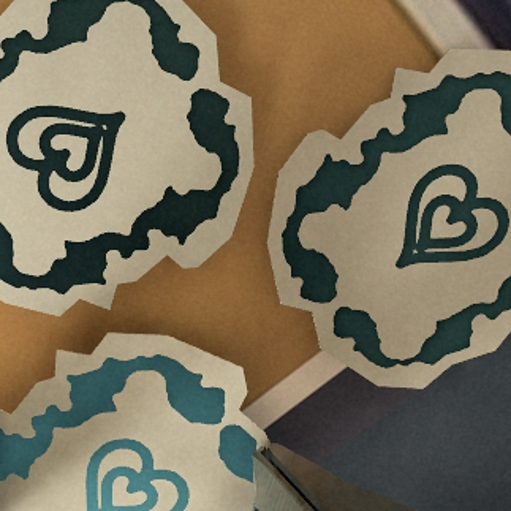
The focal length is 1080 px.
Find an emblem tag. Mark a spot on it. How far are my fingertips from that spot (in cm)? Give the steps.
Where the fingertips would meet: at (117, 488), depth ~ 19.1 cm
Emblem tag: at (62, 141), depth ~ 18.1 cm
Ahead = object depth - fingertip depth = 18.1 - 19.1 = -1.0 cm
Right of the fingertips ~ -0.9 cm
Down from the fingertips ~ -6.0 cm
Total distance = sqrt(ahead**2 + right**2 + down**2) = sqrt((-1.0)**2 + (-0.9)**2 + (-6.0)**2) = 6.1 cm
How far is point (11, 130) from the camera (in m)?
0.18
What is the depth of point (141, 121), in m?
0.18
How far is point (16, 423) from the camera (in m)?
0.18
